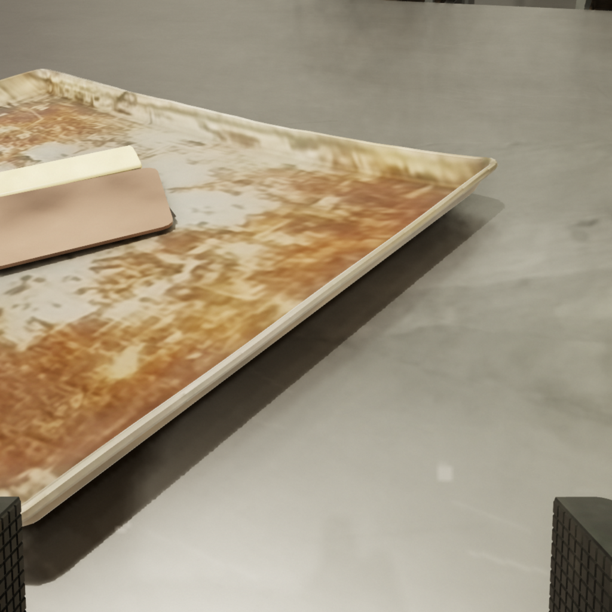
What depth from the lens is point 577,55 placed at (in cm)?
64.8

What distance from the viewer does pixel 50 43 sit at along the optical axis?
2.713 ft

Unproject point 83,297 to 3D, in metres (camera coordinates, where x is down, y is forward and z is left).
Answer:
(-0.004, 0.341, 0.111)

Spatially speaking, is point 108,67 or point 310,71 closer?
point 310,71

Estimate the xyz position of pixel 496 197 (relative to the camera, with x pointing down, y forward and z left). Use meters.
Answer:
(-0.065, 0.412, -0.115)

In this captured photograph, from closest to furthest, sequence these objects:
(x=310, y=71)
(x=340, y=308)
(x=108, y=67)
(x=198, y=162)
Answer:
(x=340, y=308)
(x=198, y=162)
(x=310, y=71)
(x=108, y=67)

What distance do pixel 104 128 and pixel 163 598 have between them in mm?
427

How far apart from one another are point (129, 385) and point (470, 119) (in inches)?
14.26

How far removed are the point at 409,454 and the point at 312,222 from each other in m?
0.177

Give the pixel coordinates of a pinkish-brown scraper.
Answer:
[60, 210]

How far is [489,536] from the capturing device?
0.708ft

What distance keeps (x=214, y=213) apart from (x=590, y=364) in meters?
0.229

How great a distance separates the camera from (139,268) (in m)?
0.361

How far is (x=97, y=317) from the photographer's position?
1.063 ft

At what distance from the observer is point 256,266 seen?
1.150 ft

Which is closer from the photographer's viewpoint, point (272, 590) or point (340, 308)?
point (272, 590)

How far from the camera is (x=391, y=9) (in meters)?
0.870

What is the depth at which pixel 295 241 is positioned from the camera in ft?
1.212
